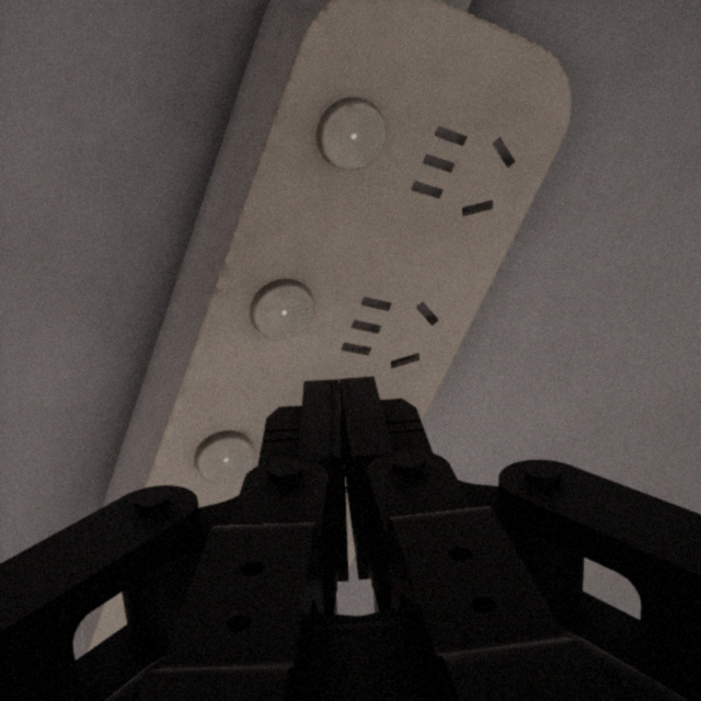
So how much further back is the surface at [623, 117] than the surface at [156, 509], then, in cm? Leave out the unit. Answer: 11.8
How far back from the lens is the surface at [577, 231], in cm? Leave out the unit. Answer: 24.1
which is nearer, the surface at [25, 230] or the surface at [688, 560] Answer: surface at [688, 560]
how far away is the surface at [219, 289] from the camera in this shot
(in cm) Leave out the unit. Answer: 17.8
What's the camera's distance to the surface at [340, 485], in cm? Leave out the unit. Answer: 12.5
